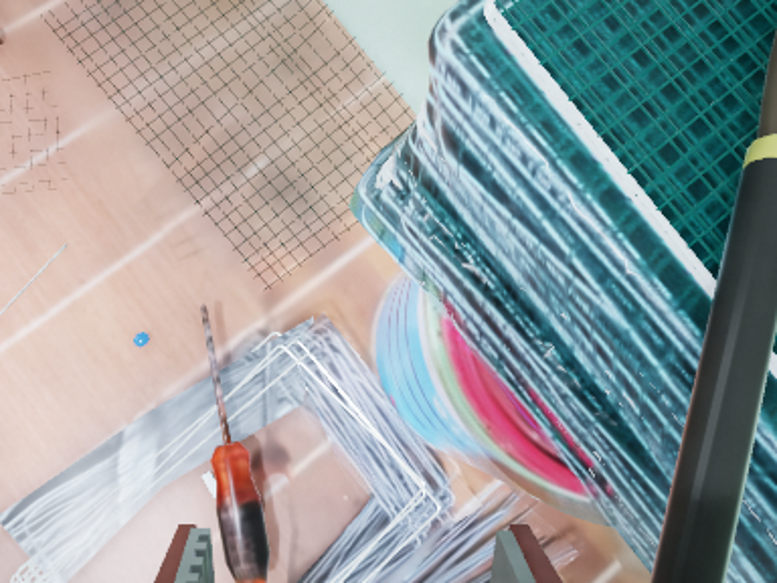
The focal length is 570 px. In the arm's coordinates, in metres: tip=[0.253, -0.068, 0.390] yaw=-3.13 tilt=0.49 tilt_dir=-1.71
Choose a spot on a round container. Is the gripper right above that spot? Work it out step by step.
Round container: at (444, 409)
Where the gripper would land: (293, 442)
Error right in the image ≈ 0.068 m
Error up in the image ≈ 0.028 m
Image right, in the arm's axes = (cos(yaw), sin(yaw)) = (cos(-3.13), sin(-3.13)) = (-1.000, -0.012)
Image up, in the arm's axes = (-sin(yaw), cos(yaw)) = (0.012, -1.000)
Move = error right · image right + error up · image up = 0.068 · (-1.000, -0.012) + 0.028 · (0.012, -1.000) = (-0.068, -0.029) m
Goal = tip + move = (0.253, -0.068) + (-0.068, -0.029) = (0.185, -0.097) m
Length of the move = √((-0.068)² + (-0.029)²) = 0.074 m
Lined up (within 0.02 m)? 0.074 ≥ 0.02, so no
